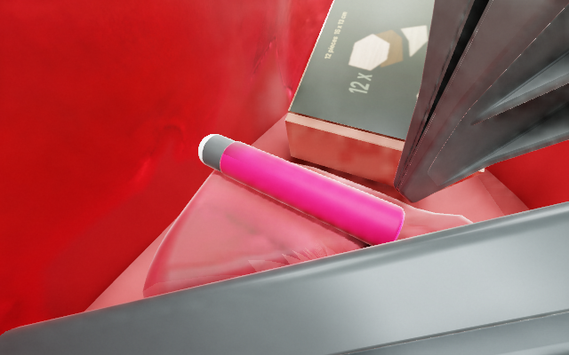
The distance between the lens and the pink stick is 0.074 m.
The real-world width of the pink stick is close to 0.016 m.
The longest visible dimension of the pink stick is 0.084 m.
